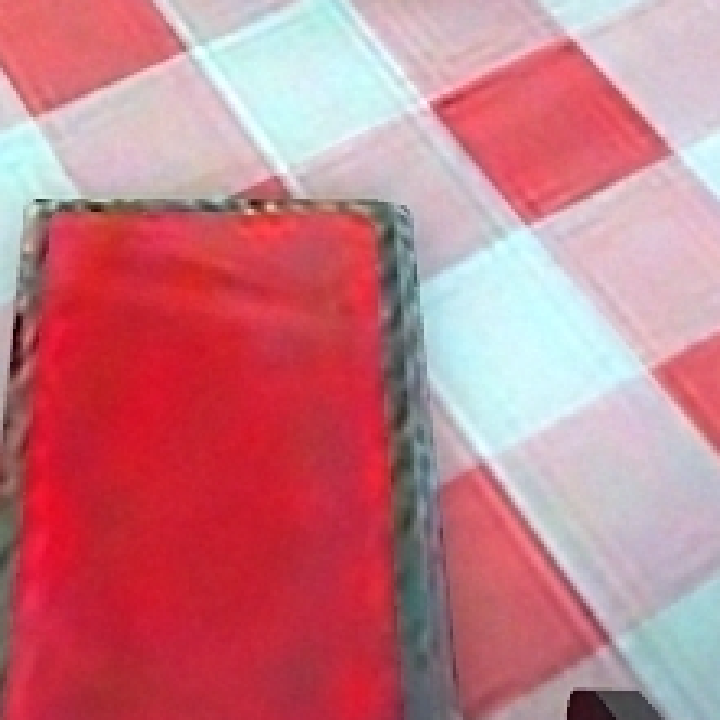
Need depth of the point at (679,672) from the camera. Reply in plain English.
The point at (679,672) sits about 22.7 centimeters away.
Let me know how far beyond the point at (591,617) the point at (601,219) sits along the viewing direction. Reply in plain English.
Close to 4.1 centimeters.
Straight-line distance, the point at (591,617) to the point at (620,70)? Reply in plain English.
That's roughly 13.1 centimeters.
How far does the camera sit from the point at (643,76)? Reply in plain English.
Around 29.0 centimeters.
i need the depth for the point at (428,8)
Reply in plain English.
I'd say 29.3 centimeters.
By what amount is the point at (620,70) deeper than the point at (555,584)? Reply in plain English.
5.9 centimeters more distance.
